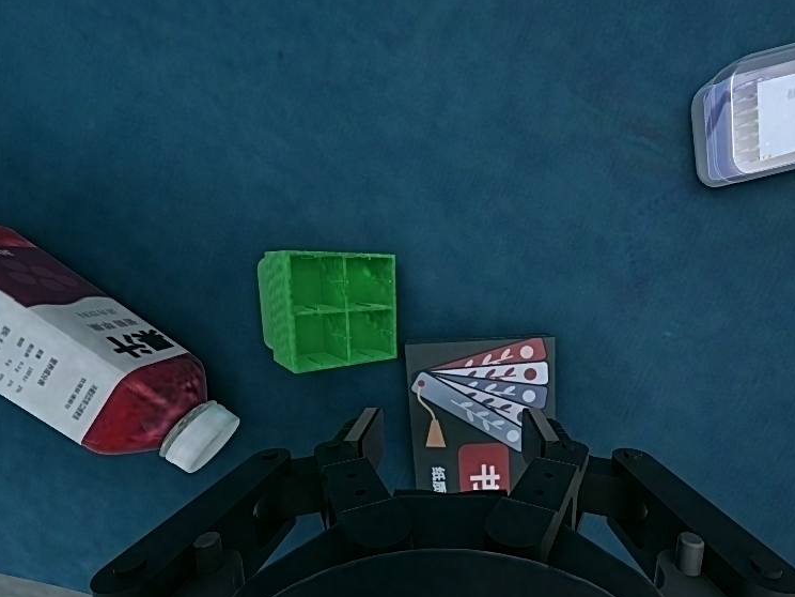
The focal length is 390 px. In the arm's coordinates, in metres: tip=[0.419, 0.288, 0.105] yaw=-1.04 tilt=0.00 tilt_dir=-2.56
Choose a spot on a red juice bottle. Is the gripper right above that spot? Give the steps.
Red juice bottle: pixel (1, 277)
Where the gripper would land: (453, 382)
Error right in the image ≈ -0.233 m
Error up in the image ≈ 0.065 m
Image right, in the arm's axes = (cos(yaw), sin(yaw)) = (cos(-1.04), sin(-1.04)) = (0.506, -0.862)
Image up, in the arm's axes = (-sin(yaw), cos(yaw)) = (0.862, 0.506)
Move = error right * image right + error up * image up = -0.233 * (0.506, -0.862) + 0.065 * (0.862, 0.506) = (-0.062, 0.234) m
Goal = tip + move = (0.419, 0.288) + (-0.062, 0.234) = (0.357, 0.522) m
Distance to move = sqrt((-0.062)^2 + 0.234^2) = 0.242 m
Lined up (within 0.02 m)? 0.242 >= 0.02, so no
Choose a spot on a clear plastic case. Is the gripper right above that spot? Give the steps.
Clear plastic case: pixel (783, 110)
Where the gripper would land: (453, 382)
Error right in the image ≈ 0.170 m
Error up in the image ≈ 0.149 m
Image right, in the arm's axes = (cos(yaw), sin(yaw)) = (cos(-1.04), sin(-1.04)) = (0.506, -0.862)
Image up, in the arm's axes = (-sin(yaw), cos(yaw)) = (0.862, 0.506)
Move = error right * image right + error up * image up = 0.170 * (0.506, -0.862) + 0.149 * (0.862, 0.506) = (0.214, -0.071) m
Goal = tip + move = (0.419, 0.288) + (0.214, -0.071) = (0.633, 0.217) m
Distance to move = sqrt(0.214^2 + (-0.071)^2) = 0.225 m
Lined up (within 0.02 m)? 0.225 >= 0.02, so no
